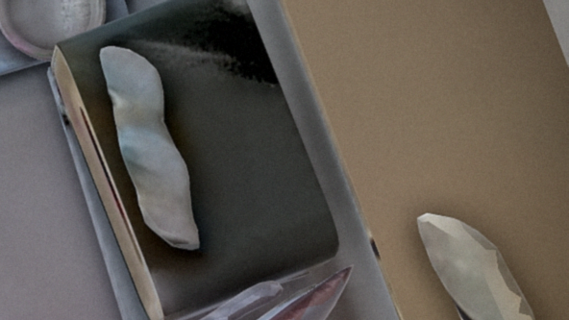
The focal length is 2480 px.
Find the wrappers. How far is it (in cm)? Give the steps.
Location: (163, 165)
Opposite edges: (120, 48), (179, 247)
Span in the image = sqrt((179 - 120)^2 + (247 - 48)^2) = 208 px
Actual span ≈ 12.6 cm
Depth = focal length * actual span / span in the image = 2480 * 12.6 / 208 = 150.2 cm
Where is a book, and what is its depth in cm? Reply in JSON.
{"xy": [117, 272], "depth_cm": 164.3}
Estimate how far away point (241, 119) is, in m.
1.53
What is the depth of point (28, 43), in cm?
165.4
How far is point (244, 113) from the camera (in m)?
1.53
